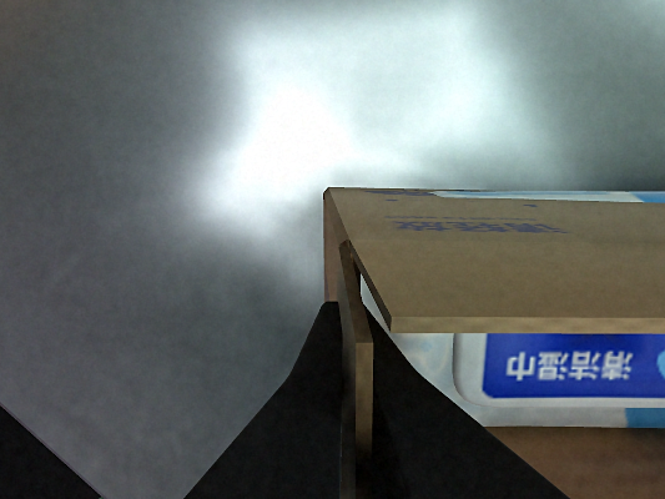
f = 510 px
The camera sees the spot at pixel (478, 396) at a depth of 0.182 m.
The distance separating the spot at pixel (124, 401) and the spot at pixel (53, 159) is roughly 0.102 m.
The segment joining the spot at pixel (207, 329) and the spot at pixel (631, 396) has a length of 0.163 m.
